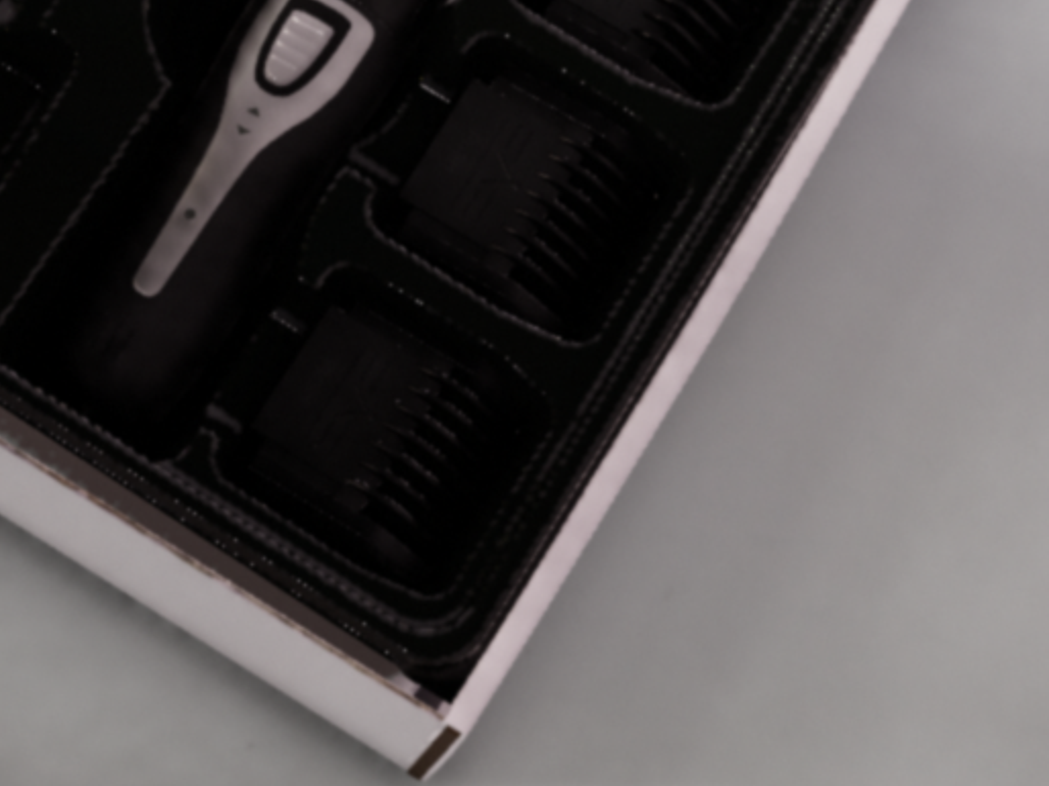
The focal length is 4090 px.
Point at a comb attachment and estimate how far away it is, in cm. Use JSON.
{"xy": [356, 417], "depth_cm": 83.9}
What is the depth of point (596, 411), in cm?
83.5
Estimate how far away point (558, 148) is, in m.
0.862
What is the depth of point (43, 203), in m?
0.840
